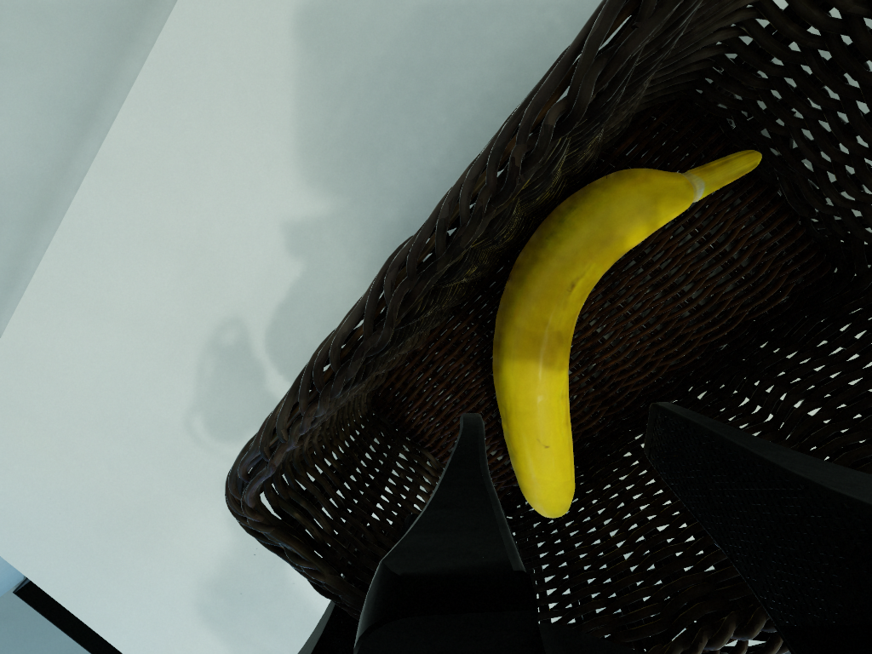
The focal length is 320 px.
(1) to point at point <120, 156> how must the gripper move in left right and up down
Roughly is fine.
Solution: Left by 10 inches, then up by 4 inches.
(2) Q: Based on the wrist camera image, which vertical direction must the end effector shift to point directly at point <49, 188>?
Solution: Up.
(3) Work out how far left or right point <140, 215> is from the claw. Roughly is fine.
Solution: Left by 10 inches.
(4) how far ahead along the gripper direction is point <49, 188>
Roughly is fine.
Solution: 6 inches.
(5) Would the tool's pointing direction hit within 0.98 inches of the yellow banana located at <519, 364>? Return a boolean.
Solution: True
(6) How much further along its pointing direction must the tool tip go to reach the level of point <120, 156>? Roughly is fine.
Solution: 5 inches.
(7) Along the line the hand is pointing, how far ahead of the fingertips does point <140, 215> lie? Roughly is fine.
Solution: 5 inches.
